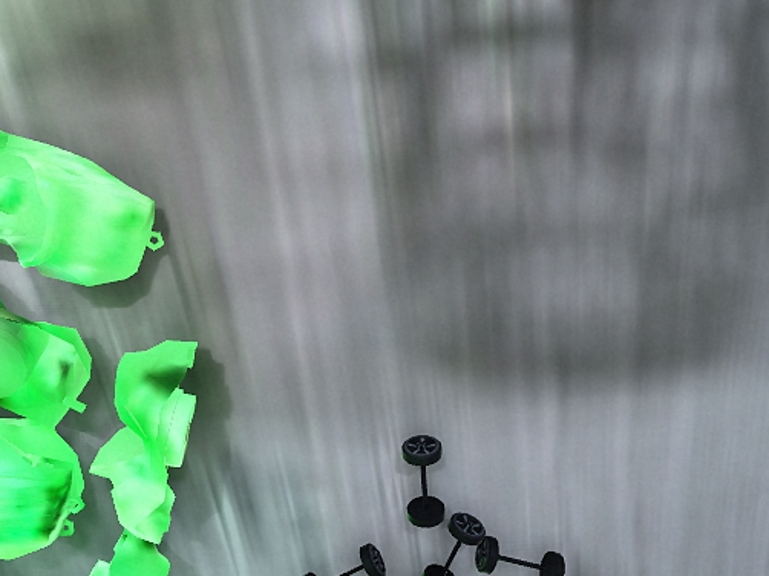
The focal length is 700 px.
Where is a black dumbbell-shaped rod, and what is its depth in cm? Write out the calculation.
Position in the image: (431, 512)
Opposite edges: (421, 435), (425, 528)
Size in the image = √((425 − 421)² + (528 − 435)²) = 93 px
Actual size ≈ 3.0 cm
Depth = focal length × actual size / size in the image = 700 × 3.0 / 93 = 22.6 cm
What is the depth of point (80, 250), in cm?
17.6
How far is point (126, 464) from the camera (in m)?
0.192
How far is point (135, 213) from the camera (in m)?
0.178
